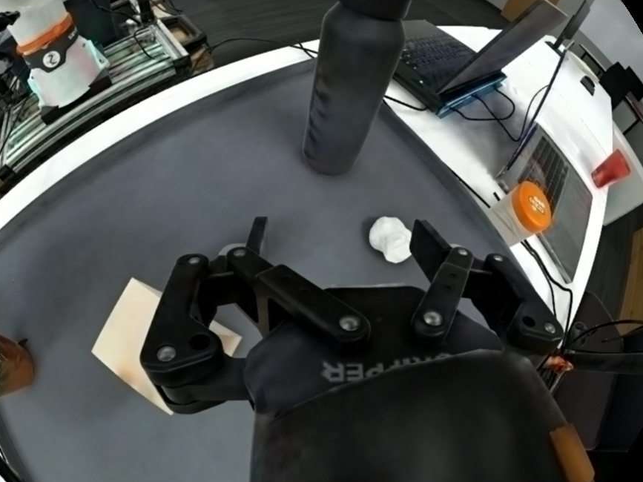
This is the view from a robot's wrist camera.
Input: What is the lateral distance, with direction, from the gripper tips to the black flask at (339, 126)? Measure in inches. Count right as positive.
Output: 0.7
Input: How far up or down in the gripper frame must the TCP shift to be aligned with the point at (345, 71)? Measure in inches. Use signs: + is up.
Output: 3.9
Input: How distant is the jar at (508, 230) from the gripper fingertips? Measure in inches.
Output: 12.0
Input: Please estimate how far the black flask at (339, 126) lies ahead of the gripper tips along its pointing axis. Measure in inches.
Output: 5.3
Input: What distance lies between the point at (58, 276) and the tips of the gripper? Measure in inches.
Output: 14.4
Input: In the tool frame, what's the up-or-down component of the offset to the black flask at (339, 126) from the tool axis? Measure in inches. Positive means up.
Output: 1.8
